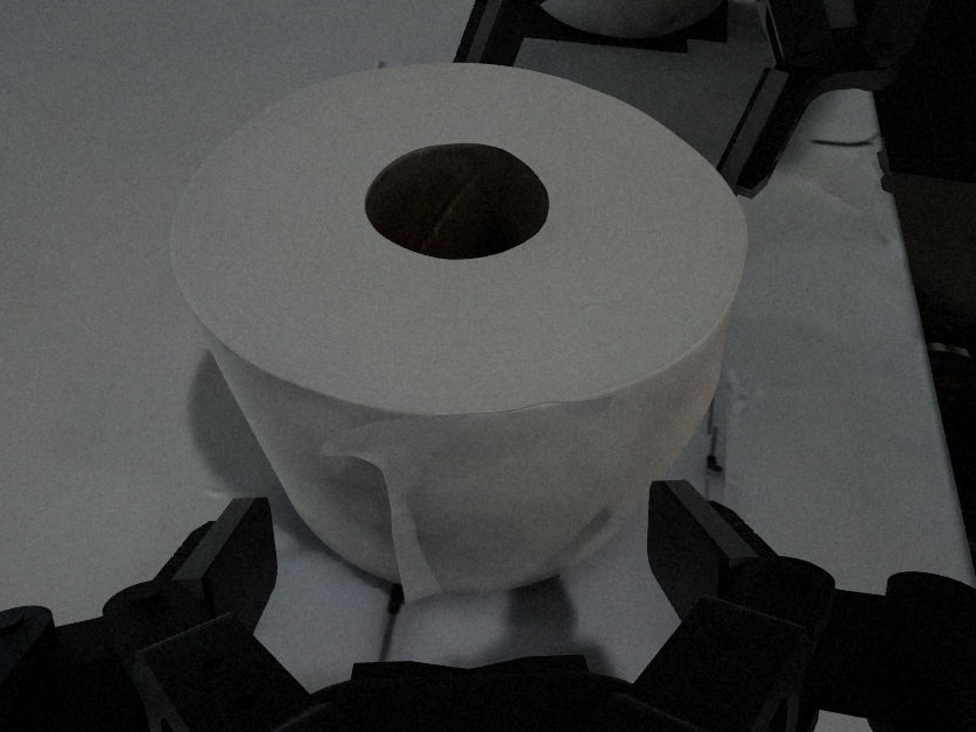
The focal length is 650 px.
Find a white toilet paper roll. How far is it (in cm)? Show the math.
Position in the image: (352, 238)
Opposite edges: (251, 428), (720, 175)
Size in pixels = sqrt((720 - 251)^2 + (428 - 175)^2) = 533 px
True size ≈ 12.9 cm
Depth = focal length * true size / size in pixels = 650 * 12.9 / 533 = 15.7 cm
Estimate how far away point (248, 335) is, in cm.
13.5
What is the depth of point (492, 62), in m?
0.224
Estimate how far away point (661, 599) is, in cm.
20.5
